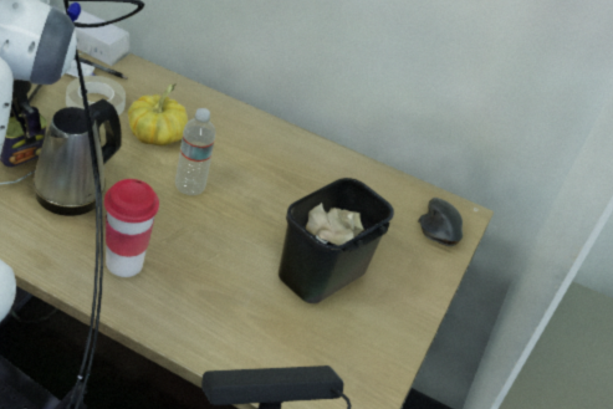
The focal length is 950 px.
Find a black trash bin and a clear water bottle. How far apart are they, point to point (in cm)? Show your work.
Black trash bin: at (315, 271), depth ≈ 166.9 cm
Clear water bottle: at (190, 174), depth ≈ 187.8 cm
Gap in the image plane ≈ 27.4 cm
Depth gap = 187.8 - 166.9 = 20.9 cm
Total distance = sqrt(gap in the image plane^2 + depth gap^2) = sqrt(27.4^2 + 20.9^2) = 34.5 cm
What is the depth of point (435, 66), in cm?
200.4
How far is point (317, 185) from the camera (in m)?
2.00
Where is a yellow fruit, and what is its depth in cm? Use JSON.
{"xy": [144, 118], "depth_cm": 199.2}
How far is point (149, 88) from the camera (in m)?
2.19
